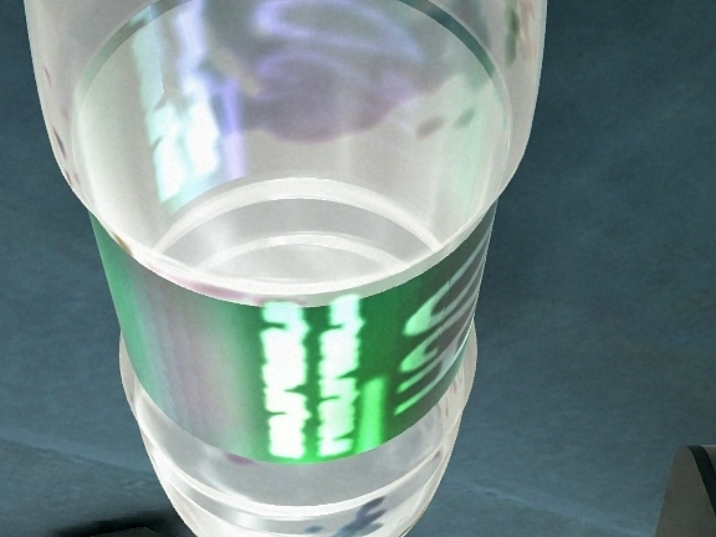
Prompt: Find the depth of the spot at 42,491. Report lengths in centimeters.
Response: 35.8 cm or so.

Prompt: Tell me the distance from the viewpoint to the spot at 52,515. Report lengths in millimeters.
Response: Roughly 374 mm.

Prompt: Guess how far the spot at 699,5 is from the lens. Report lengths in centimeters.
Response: About 19.6 cm from the camera.

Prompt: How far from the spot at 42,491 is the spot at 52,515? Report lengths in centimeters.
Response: Somewhere around 1.9 cm.

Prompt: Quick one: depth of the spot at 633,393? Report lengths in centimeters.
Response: The depth is 31.1 cm.

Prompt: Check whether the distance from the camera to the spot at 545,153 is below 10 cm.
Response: No

